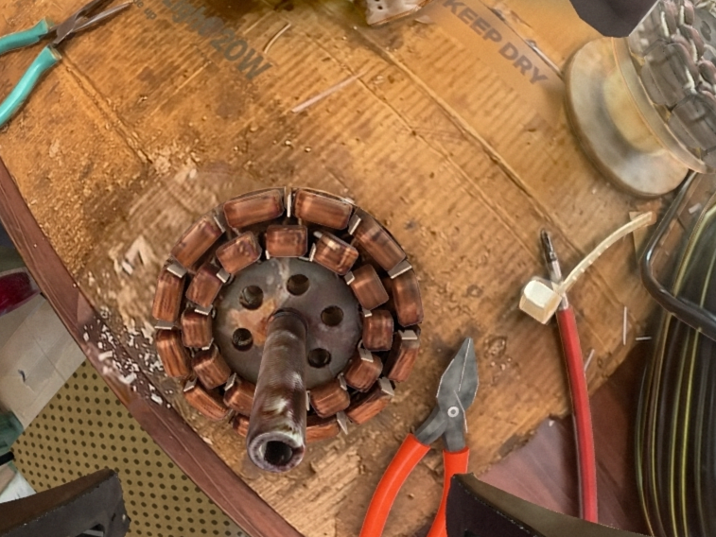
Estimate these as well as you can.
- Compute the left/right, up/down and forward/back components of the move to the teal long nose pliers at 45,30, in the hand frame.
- 20.5cm left, 21.0cm up and 21.6cm forward, relative to the hand.
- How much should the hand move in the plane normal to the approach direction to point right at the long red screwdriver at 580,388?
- Aligning the claw with the long red screwdriver at 580,388 in the gripper frame takes 17.6cm right and 4.4cm down.
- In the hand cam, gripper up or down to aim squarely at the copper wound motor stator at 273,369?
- Up, in its own frame.
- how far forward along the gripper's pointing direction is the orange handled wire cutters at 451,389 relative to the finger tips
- Around 12.8cm forward.
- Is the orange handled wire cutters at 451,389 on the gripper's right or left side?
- That's right.
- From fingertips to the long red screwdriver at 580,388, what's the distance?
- About 21.8cm straight-line.
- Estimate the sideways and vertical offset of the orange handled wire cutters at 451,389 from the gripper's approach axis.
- To line the gripper up with the orange handled wire cutters at 451,389 in its own frame, it should move 8.8cm right and 3.8cm down.
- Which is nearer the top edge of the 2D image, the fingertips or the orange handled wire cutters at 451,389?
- The orange handled wire cutters at 451,389 is nearer the top of the 2D image than the fingertips.
